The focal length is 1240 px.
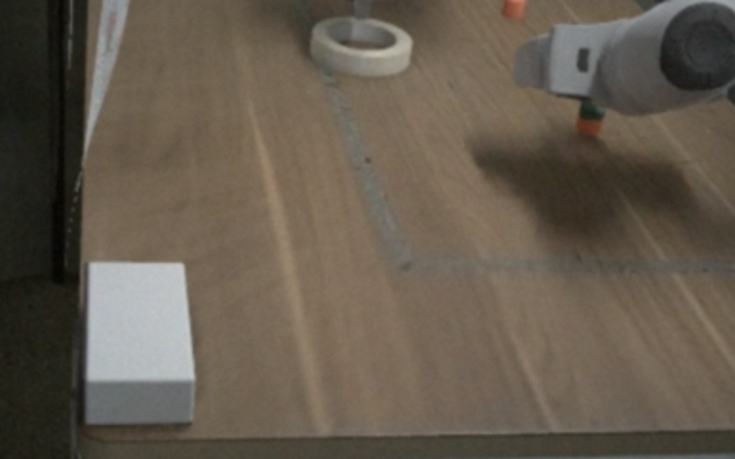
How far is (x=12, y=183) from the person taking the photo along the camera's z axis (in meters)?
2.322

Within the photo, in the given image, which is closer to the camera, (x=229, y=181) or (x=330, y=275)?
(x=330, y=275)

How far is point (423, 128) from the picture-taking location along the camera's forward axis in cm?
128.0

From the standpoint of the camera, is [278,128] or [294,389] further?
[278,128]

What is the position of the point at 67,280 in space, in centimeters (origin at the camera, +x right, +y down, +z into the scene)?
(-59.7, 10.2, 244.8)

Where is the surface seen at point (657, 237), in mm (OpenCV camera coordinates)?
(266, 7, 1147)

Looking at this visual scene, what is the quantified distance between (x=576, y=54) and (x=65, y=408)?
1.313m

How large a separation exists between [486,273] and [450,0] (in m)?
0.646

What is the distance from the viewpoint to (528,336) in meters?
0.985

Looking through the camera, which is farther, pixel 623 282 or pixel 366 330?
pixel 623 282

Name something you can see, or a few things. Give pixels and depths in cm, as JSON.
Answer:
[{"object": "tape roll", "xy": [398, 39], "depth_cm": 141.5}, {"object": "white box", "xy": [126, 345], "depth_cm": 83.7}]

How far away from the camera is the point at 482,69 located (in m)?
1.431

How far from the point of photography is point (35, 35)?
2.191 metres

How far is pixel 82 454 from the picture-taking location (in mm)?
833

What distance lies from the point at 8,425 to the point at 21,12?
717 millimetres

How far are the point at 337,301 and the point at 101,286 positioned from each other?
0.645ft

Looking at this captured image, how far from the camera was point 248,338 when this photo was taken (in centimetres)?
93.5

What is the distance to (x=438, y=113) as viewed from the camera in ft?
4.317
